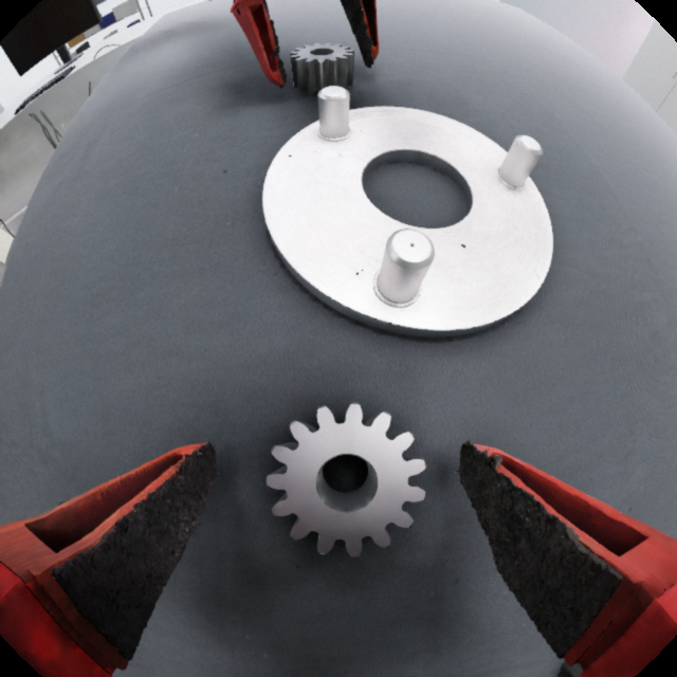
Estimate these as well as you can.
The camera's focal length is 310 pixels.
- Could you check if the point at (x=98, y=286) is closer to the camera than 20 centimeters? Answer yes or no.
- yes
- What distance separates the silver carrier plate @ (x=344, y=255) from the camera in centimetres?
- About 11.1 centimeters.
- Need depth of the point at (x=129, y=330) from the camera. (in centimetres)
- Depth: 11.2 centimeters.
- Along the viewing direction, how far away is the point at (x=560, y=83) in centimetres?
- 19.5 centimeters from the camera.
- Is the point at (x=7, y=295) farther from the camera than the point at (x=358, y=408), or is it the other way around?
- The farther one is the point at (x=7, y=295).
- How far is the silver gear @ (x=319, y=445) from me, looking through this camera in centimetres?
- Looks like 7.5 centimeters.
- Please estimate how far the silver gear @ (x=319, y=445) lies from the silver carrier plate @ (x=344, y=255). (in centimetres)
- Estimated: 6.8 centimeters.
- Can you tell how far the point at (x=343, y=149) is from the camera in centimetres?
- The point at (x=343, y=149) sits about 12.9 centimeters away.
